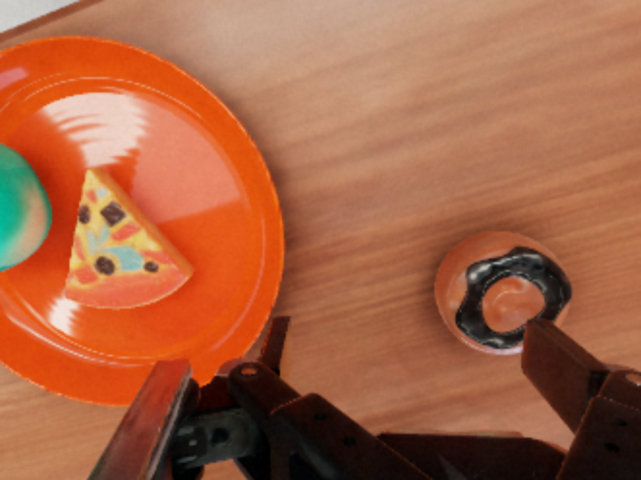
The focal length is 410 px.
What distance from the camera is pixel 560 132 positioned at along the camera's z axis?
0.650ft

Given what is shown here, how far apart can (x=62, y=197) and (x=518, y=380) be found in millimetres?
264

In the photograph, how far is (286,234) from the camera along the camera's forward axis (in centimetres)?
21.6

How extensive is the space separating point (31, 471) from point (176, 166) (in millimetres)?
226

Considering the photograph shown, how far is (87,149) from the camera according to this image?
204 mm

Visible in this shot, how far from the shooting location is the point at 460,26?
18.8 centimetres

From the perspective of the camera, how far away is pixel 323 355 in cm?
23.3

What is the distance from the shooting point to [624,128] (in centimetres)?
19.7

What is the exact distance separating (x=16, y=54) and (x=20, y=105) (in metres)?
0.029

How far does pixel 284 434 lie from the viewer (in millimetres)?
85

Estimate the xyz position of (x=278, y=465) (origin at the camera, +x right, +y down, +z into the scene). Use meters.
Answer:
(-0.009, 0.049, 0.089)

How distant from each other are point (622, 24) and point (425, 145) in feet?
0.320

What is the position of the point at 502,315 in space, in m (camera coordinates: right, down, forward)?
(0.086, 0.036, 0.197)

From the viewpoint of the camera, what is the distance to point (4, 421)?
0.252 m

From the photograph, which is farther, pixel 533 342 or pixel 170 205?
pixel 170 205

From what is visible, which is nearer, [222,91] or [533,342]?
[533,342]

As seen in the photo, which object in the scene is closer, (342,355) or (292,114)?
(292,114)
